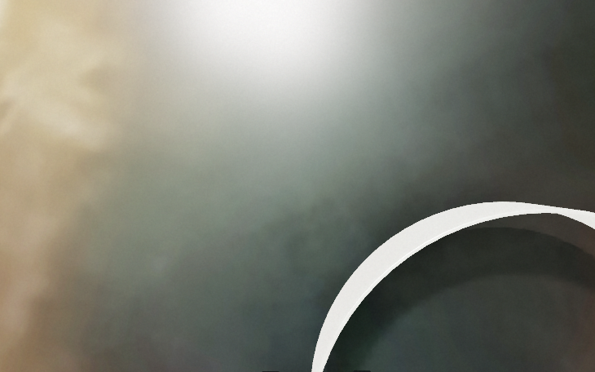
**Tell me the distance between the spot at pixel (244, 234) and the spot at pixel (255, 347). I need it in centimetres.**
3.5

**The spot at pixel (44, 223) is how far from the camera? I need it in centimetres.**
18.2

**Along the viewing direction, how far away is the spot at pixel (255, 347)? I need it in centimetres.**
17.9

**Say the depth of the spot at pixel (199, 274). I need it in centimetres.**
18.0

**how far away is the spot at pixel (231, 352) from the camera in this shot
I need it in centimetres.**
17.9

